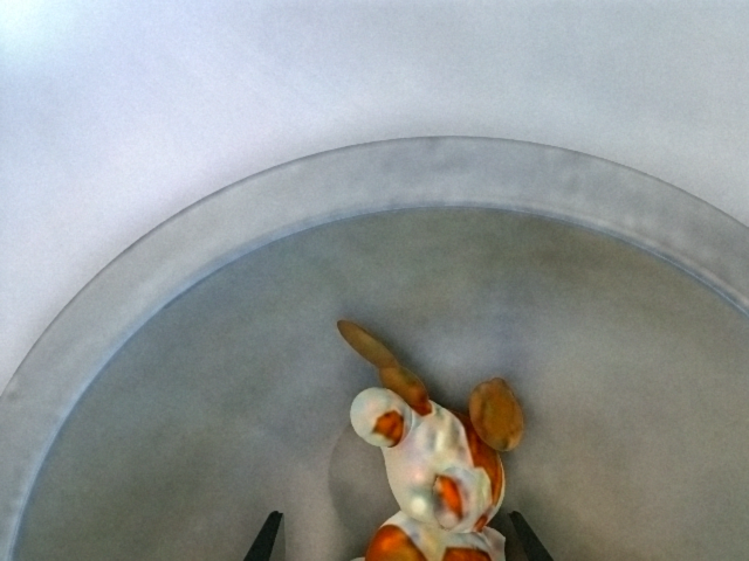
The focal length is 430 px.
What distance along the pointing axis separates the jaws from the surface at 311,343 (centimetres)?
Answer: 2.0
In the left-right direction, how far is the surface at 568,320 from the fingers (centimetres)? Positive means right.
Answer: 3.9
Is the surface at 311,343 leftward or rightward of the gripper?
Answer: left
